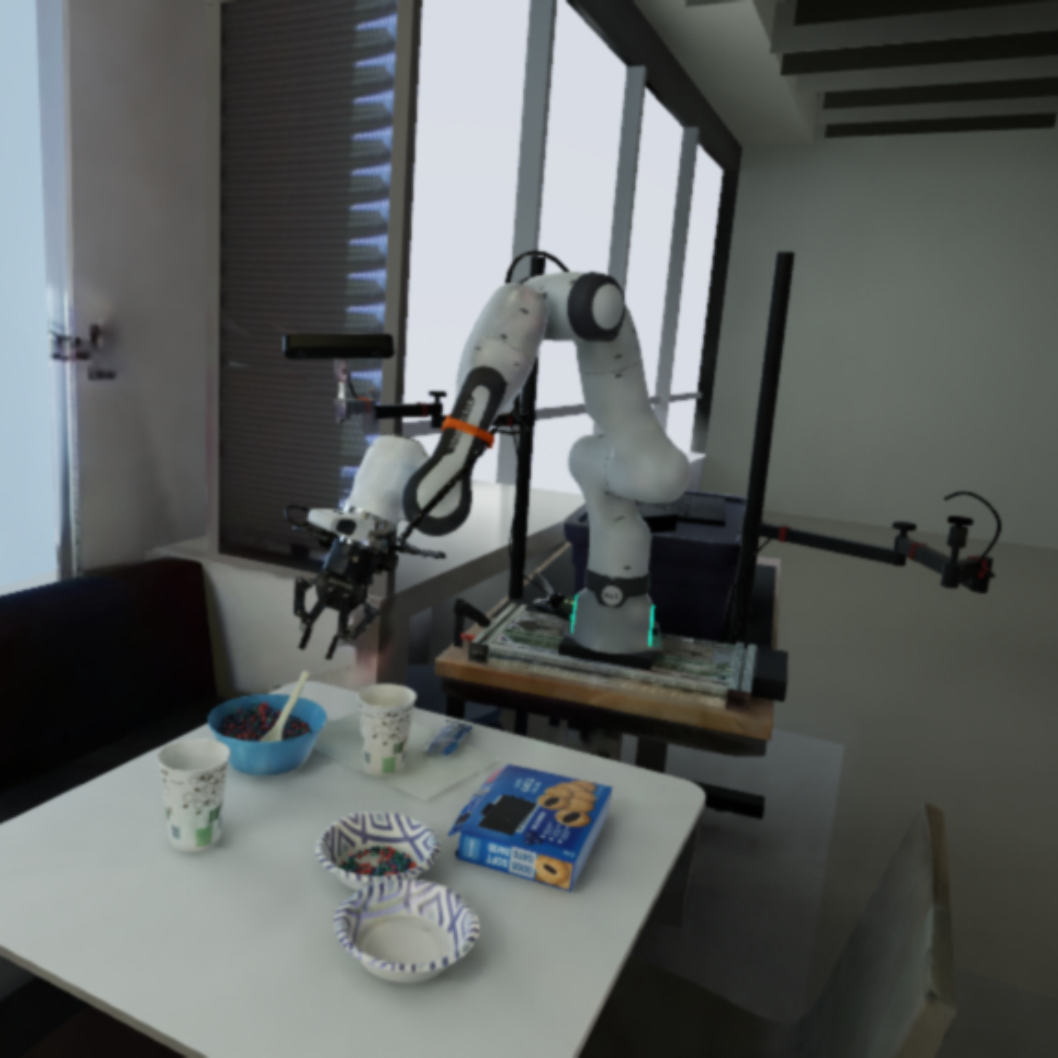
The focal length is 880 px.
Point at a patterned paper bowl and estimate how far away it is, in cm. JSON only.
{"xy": [384, 825], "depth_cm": 110.9}
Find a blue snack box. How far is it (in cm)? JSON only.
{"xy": [500, 823], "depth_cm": 109.1}
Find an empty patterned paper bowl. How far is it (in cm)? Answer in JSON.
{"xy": [397, 937], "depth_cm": 93.5}
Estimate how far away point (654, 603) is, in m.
1.860
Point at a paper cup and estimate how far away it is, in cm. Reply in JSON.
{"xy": [199, 792], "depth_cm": 105.1}
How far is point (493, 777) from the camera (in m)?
1.223
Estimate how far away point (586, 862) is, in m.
1.096
